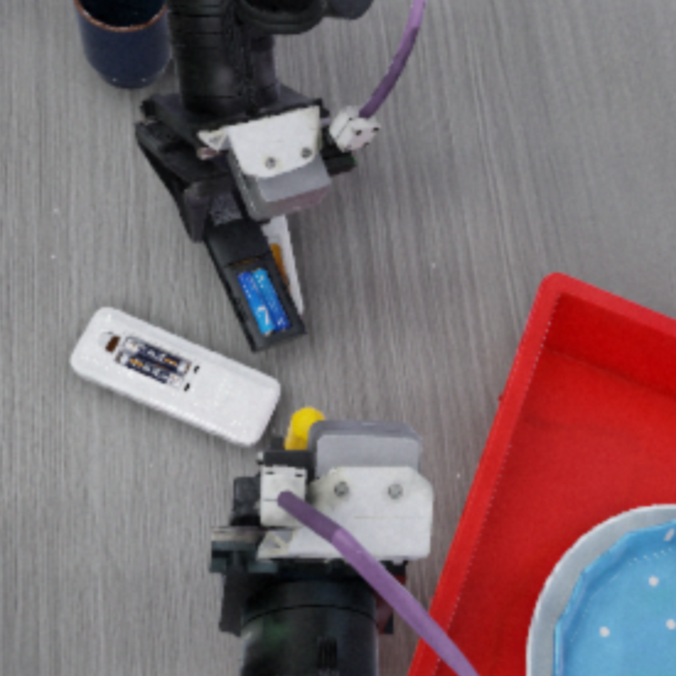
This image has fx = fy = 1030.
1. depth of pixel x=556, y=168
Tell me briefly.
The camera is 786 mm from pixel x=556, y=168.
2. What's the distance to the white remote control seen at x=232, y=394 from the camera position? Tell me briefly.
I'd say 672 mm.
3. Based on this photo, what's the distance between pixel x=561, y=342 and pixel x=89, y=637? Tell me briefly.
About 365 mm, straight-line.
